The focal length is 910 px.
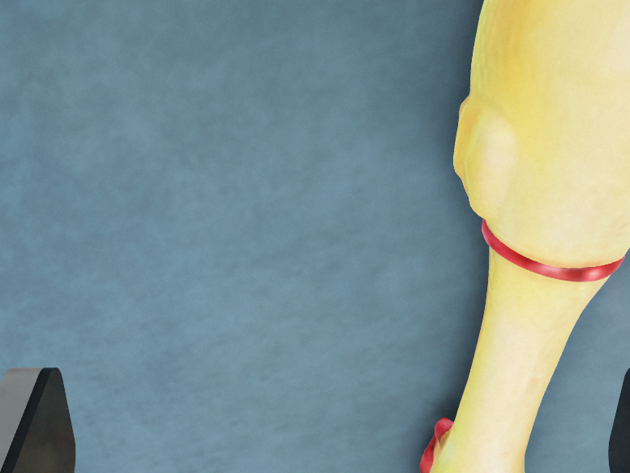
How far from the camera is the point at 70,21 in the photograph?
0.950 feet

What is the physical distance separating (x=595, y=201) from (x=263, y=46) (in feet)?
0.373

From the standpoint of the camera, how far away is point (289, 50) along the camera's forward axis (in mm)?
288

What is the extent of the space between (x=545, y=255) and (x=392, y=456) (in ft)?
0.430

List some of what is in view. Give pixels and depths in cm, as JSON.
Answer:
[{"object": "yellow rubber chicken", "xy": [556, 148], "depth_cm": 23.4}]

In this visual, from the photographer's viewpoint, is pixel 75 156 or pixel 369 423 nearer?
pixel 75 156

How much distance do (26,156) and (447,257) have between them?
0.149 metres

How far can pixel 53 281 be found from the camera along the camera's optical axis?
0.334 metres

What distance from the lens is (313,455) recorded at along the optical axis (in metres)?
0.361

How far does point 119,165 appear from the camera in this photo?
0.311m

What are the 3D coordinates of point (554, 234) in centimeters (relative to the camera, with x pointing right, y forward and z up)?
(6.7, 25.6, 0.0)

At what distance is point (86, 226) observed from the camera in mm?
323

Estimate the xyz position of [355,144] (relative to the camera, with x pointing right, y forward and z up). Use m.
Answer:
(0.013, 0.300, 0.030)

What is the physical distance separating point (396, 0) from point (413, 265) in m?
0.092

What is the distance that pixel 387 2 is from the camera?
0.913ft

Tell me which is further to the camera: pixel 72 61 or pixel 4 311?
pixel 4 311

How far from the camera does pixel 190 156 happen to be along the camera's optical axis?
0.307 metres

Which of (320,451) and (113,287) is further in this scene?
(320,451)
